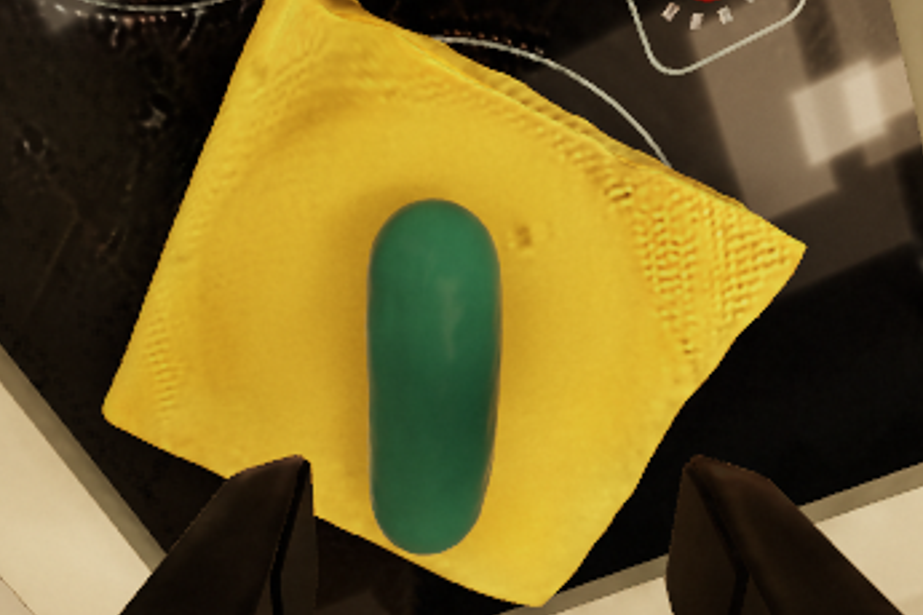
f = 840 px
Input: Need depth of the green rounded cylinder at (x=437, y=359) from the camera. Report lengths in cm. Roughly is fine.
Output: Looking through the camera, the green rounded cylinder at (x=437, y=359) is about 14 cm away.
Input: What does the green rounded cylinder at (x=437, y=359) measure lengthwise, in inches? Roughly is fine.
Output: Measured along its longest side, the green rounded cylinder at (x=437, y=359) is about 3 in.
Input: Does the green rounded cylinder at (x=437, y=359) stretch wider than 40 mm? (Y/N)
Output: N
